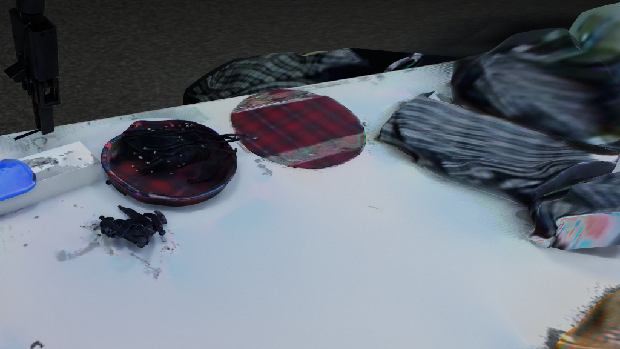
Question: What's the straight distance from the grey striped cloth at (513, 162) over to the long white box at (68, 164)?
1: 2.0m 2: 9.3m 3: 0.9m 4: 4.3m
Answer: 3

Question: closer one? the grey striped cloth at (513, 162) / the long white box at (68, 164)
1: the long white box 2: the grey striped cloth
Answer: 1

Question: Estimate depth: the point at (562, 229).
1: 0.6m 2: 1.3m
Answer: 2

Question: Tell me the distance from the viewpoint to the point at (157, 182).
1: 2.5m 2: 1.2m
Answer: 2

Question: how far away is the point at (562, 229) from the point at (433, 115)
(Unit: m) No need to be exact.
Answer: 0.4m

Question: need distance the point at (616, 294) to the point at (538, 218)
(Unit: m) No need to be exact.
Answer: 0.2m

